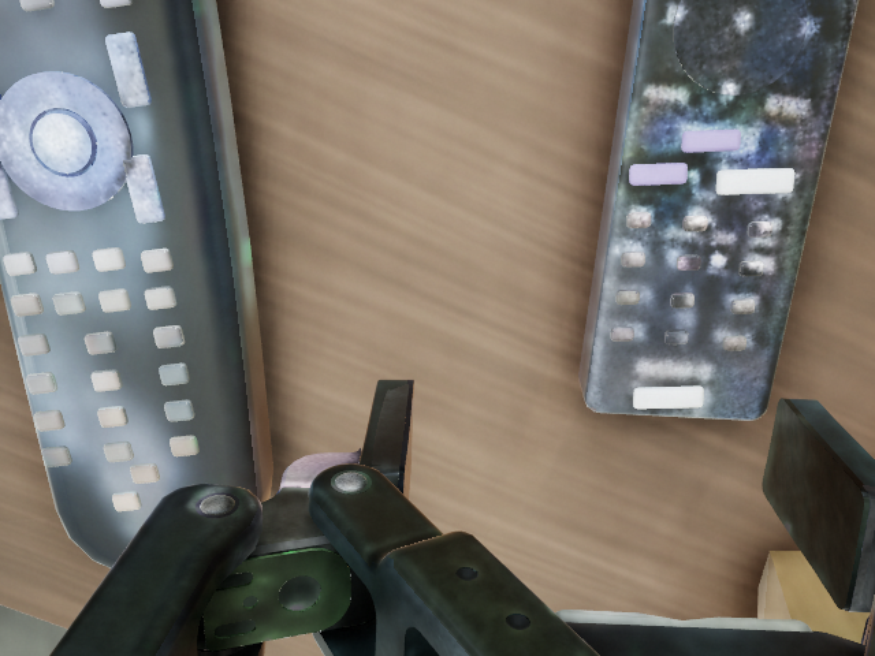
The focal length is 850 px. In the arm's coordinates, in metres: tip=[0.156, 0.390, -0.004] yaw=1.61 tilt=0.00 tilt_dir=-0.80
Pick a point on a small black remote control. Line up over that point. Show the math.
Small black remote control: at (689, 209)
Spot straight below the gripper: (561, 338)
Offset right in the image ≈ 0.023 m
Offset up in the image ≈ 0.038 m
Image right, in the arm's axes = (cos(yaw), sin(yaw)) = (cos(1.61), sin(1.61)) = (-0.039, 0.999)
Image up, in the arm's axes = (-sin(yaw), cos(yaw)) = (-0.999, -0.039)
Move = offset right × image right + offset up × image up = 0.023 × (-0.039, 0.999) + 0.038 × (-0.999, -0.039) = (-0.039, 0.021) m
Goal = tip + move = (0.156, 0.390) + (-0.039, 0.021) = (0.117, 0.411) m
Length of the move = √((-0.039)² + 0.021²) = 0.044 m
Already lined up (within 0.02 m)? 0.044 ≥ 0.02, so no
